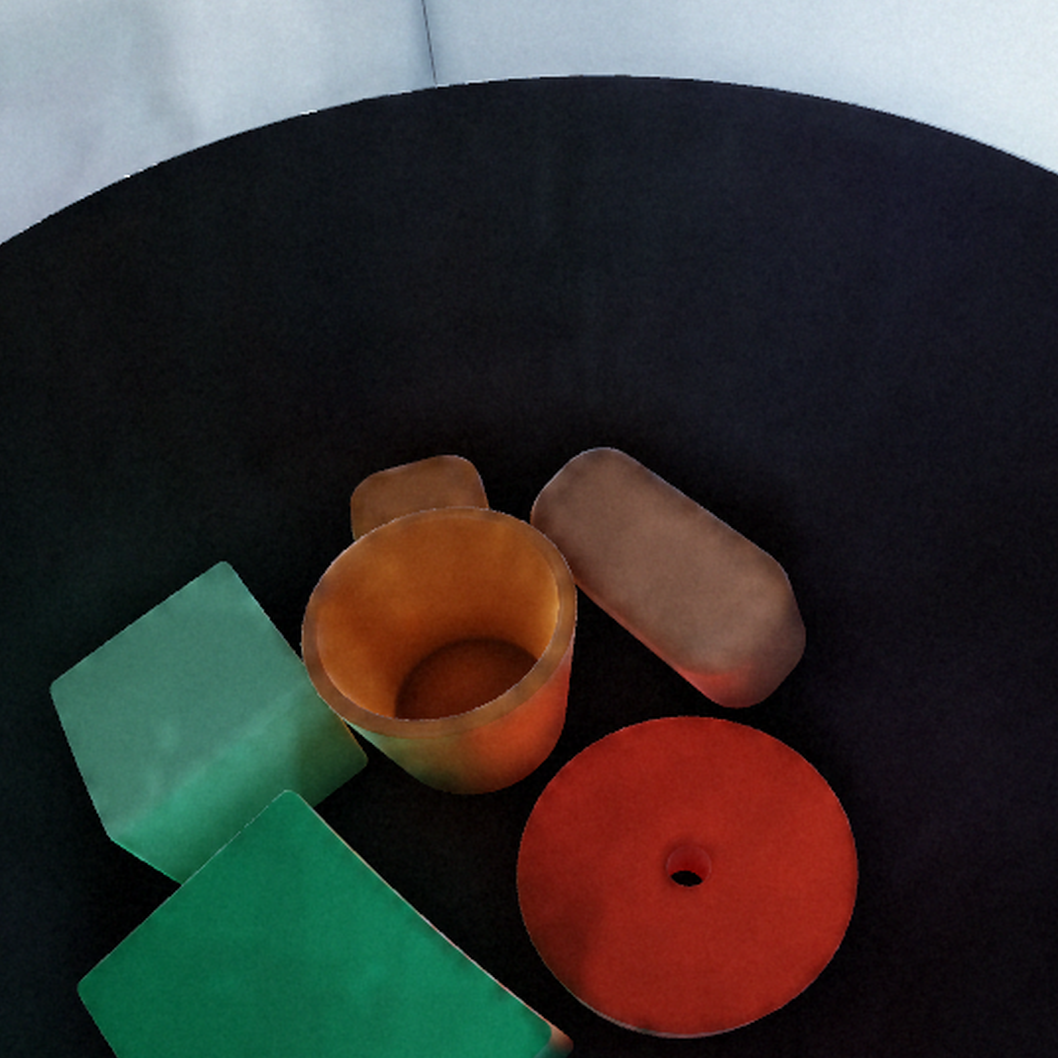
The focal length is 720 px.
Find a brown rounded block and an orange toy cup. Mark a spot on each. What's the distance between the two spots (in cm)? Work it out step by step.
Brown rounded block: at (749, 651), depth: about 7.2 cm
Orange toy cup: at (389, 623), depth: about 8.9 cm
Gap across the image: about 4.2 cm
Depth gap = 8.9 - 7.2 = 1.7 cm
Straight-line distance = sqrt(gap across the image^2 + depth gap^2) = sqrt(4.2^2 + 1.7^2) = 4.5 cm
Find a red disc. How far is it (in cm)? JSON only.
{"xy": [653, 982], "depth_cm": 5.7}
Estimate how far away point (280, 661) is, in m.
0.074
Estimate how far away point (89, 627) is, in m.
0.091
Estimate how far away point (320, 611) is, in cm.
7.6
